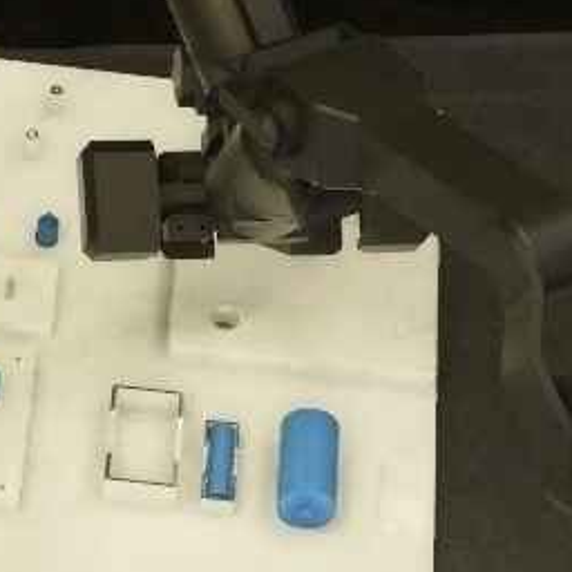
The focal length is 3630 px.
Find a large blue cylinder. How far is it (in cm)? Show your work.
Location: (309, 492)
Edge pixels: (305, 529), (310, 409)
Apparent size = sqrt((310 - 305)**2 + (529 - 409)**2) = 120 px
Physical size ~ 6.6 cm
Distance = focal length * physical size / apparent size = 3630 * 6.6 / 120 = 199.7 cm
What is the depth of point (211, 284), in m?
2.05
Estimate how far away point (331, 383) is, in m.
2.03
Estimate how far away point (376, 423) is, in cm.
201.6
